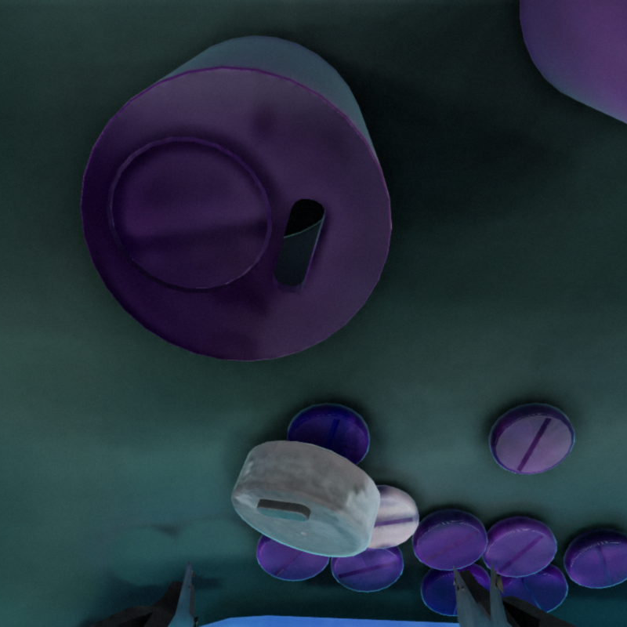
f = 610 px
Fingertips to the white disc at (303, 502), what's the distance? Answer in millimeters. approx. 12 mm
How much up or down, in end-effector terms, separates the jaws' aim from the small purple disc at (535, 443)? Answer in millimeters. up by 4 mm
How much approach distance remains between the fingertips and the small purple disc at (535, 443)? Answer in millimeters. approx. 22 mm
